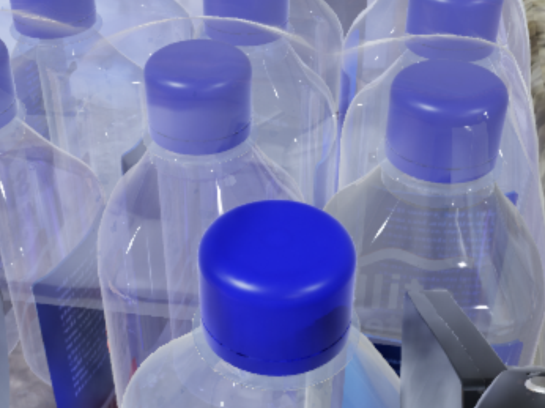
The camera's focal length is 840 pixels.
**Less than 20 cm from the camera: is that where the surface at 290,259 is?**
yes

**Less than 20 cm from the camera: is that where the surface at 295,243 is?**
yes

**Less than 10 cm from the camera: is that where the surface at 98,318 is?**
no

